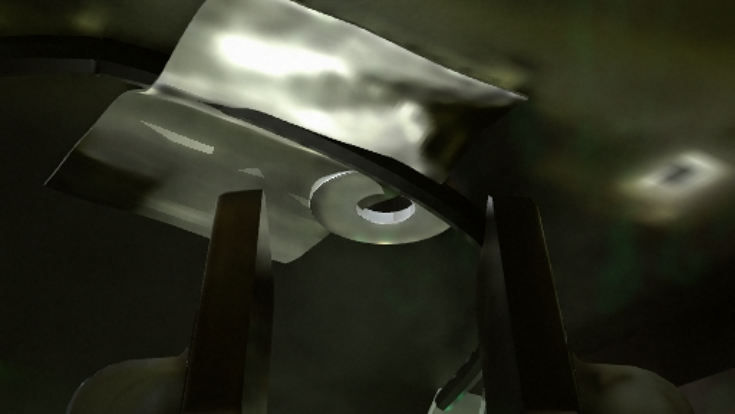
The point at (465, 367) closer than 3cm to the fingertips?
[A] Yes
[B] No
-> B
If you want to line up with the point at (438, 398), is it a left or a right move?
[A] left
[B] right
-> B
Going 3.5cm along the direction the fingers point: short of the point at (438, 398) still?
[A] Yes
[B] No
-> B
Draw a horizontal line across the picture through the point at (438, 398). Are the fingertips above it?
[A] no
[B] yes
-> B
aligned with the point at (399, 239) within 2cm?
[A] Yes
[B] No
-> A
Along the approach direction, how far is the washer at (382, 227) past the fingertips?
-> 0.6cm.
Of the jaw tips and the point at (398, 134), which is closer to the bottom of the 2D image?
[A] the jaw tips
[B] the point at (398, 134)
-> A
